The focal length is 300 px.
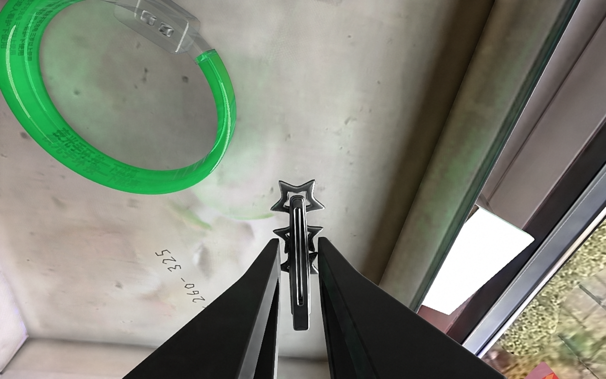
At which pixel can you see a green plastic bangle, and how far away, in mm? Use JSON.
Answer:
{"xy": [27, 80], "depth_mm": 105}

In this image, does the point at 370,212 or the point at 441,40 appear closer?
the point at 441,40

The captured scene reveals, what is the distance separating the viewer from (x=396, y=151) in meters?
0.133

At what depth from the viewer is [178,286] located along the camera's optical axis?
168 millimetres

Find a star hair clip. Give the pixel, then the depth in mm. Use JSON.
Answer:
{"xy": [299, 238], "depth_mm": 107}

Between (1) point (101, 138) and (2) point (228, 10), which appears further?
(1) point (101, 138)

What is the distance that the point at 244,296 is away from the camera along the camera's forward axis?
2.69 inches

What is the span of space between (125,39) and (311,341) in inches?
7.58

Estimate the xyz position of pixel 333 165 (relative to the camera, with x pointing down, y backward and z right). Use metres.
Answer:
(-0.011, -0.135, 0.014)

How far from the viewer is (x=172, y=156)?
130 millimetres

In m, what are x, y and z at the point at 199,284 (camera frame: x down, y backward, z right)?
(0.054, -0.167, -0.059)

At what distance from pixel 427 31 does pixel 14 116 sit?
16.6 cm

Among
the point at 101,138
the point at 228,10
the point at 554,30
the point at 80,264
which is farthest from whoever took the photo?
the point at 80,264

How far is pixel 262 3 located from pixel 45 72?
0.283ft

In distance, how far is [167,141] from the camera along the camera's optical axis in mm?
127

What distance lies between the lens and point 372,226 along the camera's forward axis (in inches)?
5.99

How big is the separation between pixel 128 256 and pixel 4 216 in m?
0.057

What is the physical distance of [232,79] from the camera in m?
0.116

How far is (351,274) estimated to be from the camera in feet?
0.257
